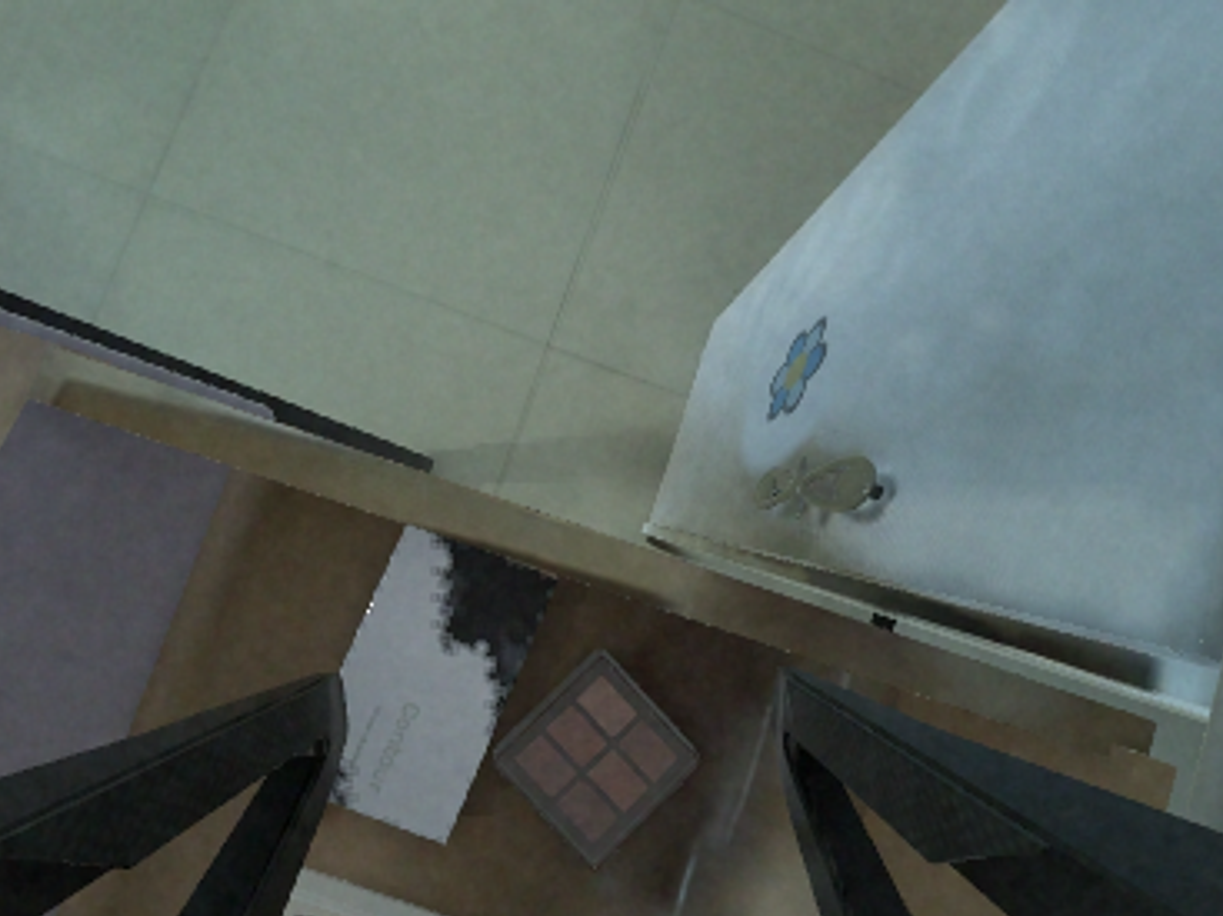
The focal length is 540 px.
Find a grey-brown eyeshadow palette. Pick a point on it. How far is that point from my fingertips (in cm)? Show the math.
Where the fingertips would meet: at (562, 712), depth: about 10.1 cm
Grey-brown eyeshadow palette: at (591, 757), depth: about 20.0 cm
Forward = object depth - fingertip depth = 20.0 - 10.1 = 9.9 cm
Right of the fingertips: about 0.4 cm
Down from the fingertips: about 6.0 cm
Distance = sqrt(forward^2 + right^2 + down^2) = sqrt(9.9^2 + 0.4^2 + 6.0^2) = 11.6 cm
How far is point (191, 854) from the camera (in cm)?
19.9
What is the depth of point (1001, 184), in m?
0.216
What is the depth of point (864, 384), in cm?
26.7
